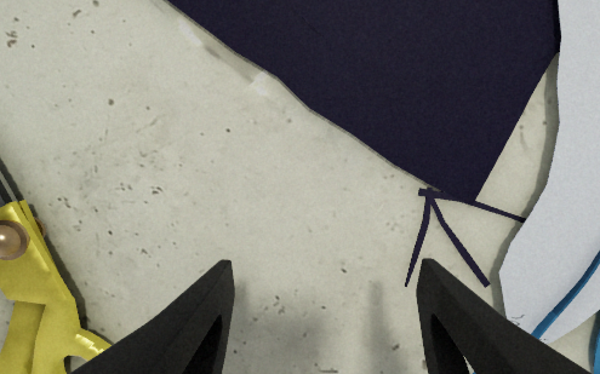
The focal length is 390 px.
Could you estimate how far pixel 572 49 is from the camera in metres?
0.14

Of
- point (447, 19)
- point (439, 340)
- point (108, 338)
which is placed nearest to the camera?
point (439, 340)

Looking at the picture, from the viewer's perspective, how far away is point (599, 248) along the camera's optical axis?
0.504 feet

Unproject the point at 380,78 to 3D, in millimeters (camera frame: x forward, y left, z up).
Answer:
(154, -33, 45)

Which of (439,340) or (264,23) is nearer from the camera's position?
(439,340)

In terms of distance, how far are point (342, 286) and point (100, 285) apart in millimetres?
106

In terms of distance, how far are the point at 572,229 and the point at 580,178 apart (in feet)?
0.07

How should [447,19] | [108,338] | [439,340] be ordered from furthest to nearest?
1. [108,338]
2. [447,19]
3. [439,340]

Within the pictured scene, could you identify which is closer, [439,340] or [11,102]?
[439,340]

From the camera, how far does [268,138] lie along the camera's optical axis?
16.3 cm

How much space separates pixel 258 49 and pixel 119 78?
59 mm

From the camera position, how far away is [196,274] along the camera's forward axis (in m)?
0.17

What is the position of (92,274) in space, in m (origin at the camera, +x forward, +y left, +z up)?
(0.176, 0.090, -0.038)

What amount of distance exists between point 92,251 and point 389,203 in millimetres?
130

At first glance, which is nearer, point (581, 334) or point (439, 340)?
point (439, 340)

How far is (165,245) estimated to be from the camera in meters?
0.17

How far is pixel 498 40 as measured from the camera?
149 mm

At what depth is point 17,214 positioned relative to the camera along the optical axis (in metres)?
0.16

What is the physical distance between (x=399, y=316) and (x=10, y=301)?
0.562 ft

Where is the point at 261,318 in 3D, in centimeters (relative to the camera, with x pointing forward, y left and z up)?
(17.6, 1.7, -5.9)

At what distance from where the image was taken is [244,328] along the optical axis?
177 mm

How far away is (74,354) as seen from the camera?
0.559 feet

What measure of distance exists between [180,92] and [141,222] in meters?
0.06
